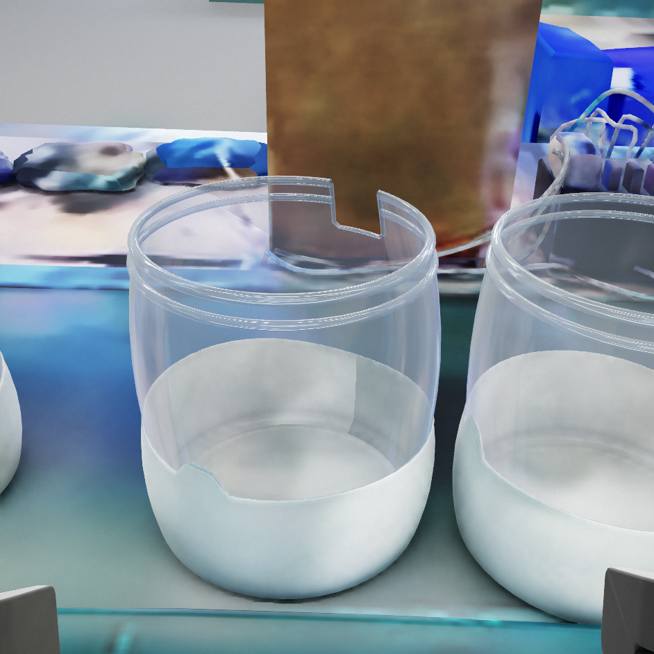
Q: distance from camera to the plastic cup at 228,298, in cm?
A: roughly 32.1 centimeters
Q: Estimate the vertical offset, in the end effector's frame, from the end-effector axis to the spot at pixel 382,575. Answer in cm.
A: down 13.8 centimeters
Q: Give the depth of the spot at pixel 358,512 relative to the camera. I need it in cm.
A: roughly 39.0 centimeters
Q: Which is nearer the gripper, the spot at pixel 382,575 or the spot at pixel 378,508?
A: the spot at pixel 378,508
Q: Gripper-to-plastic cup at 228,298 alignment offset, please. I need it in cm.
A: left 4.7 centimeters; up 2.6 centimeters
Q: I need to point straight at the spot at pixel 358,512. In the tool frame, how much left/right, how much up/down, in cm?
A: right 0.6 centimeters; down 8.5 centimeters
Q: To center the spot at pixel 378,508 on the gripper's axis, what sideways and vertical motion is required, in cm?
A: right 1.5 centimeters; down 8.5 centimeters
